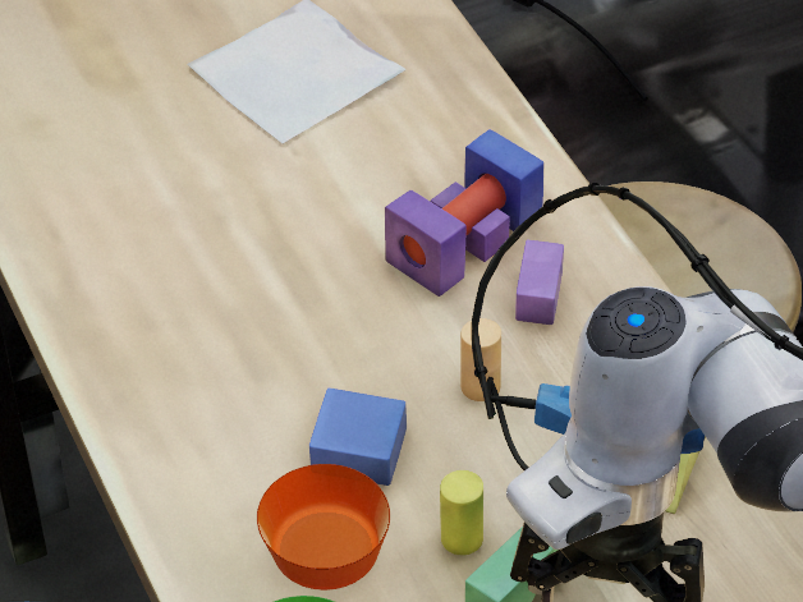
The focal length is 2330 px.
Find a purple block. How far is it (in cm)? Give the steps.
Pixel: (450, 230)
Edges: (385, 215), (465, 269)
Size in the image = sqrt((465 - 385)**2 + (269 - 215)**2) = 97 px
Actual size ~ 9.7 cm
Distance = focal length * actual size / size in the image = 2330 * 9.7 / 97 = 233.0 cm
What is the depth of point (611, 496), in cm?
173.6
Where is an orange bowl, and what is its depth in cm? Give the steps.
Pixel: (338, 545)
Edges: (297, 469), (358, 580)
Size in the image = sqrt((358 - 297)**2 + (580 - 469)**2) = 127 px
Actual size ~ 11.9 cm
Distance = focal length * actual size / size in the image = 2330 * 11.9 / 127 = 218.3 cm
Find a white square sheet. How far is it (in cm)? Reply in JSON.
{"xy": [289, 87], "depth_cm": 253.6}
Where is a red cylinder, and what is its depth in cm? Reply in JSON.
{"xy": [475, 201], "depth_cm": 233.2}
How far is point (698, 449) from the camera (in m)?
1.836
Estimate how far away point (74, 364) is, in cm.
227.6
